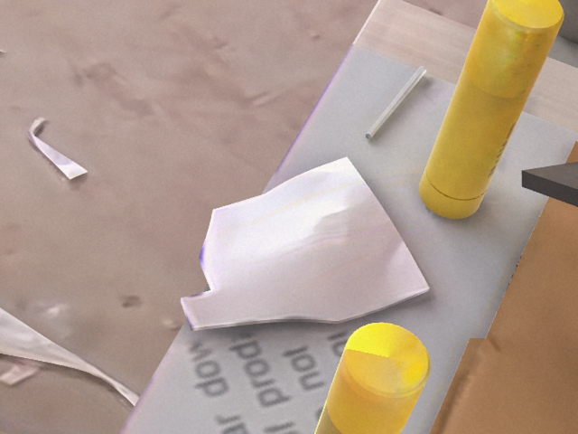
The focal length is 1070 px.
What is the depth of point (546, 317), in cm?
45.1
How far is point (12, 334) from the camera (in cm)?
94.4
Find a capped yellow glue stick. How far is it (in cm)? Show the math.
Location: (478, 149)
Edges: (438, 133), (500, 158)
Span in pixels = sqrt((500 - 438)^2 + (158 - 133)^2) = 67 px
Physical span ≈ 2.8 cm
Depth = focal length * physical span / span in pixels = 1070 * 2.8 / 67 = 44.7 cm
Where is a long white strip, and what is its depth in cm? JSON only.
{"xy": [28, 346], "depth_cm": 93.8}
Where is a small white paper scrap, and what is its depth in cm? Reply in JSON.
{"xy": [59, 158], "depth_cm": 108.3}
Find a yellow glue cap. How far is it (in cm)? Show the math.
Location: (380, 385)
Edges: (337, 367), (418, 397)
Span in pixels = sqrt((418 - 337)^2 + (397 - 367)^2) = 86 px
Physical span ≈ 2.5 cm
Depth = focal length * physical span / span in pixels = 1070 * 2.5 / 86 = 31.1 cm
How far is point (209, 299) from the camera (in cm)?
42.5
